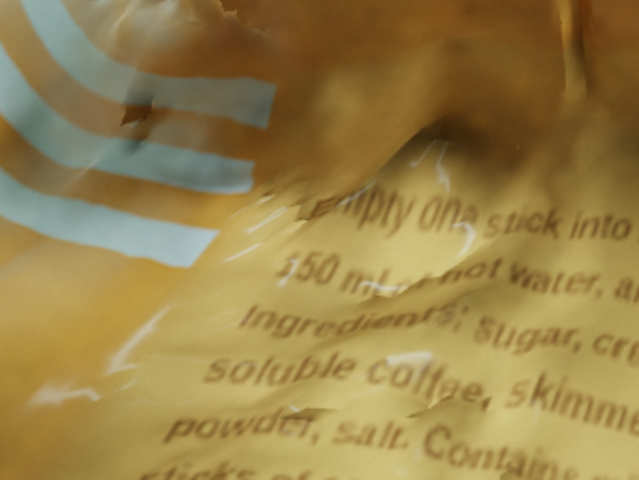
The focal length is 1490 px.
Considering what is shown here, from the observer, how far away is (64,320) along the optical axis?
0.099 m

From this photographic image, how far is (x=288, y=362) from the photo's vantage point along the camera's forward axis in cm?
9.4

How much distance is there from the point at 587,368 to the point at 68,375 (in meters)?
0.033

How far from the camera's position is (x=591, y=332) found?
0.299 feet

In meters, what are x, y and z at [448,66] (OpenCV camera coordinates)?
(0.007, -0.009, 0.079)

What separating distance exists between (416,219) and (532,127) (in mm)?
11

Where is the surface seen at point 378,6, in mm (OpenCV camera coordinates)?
(3, -11, 72)

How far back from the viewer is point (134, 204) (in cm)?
10.1

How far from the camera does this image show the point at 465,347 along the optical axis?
0.093 meters

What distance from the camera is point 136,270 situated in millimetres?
97

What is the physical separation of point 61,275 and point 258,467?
0.063ft

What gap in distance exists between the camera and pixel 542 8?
0.070m

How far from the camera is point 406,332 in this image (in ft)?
0.311

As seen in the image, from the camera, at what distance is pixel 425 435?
97 mm

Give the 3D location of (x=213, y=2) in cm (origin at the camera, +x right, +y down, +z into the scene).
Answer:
(-0.6, -1.2, 7.8)
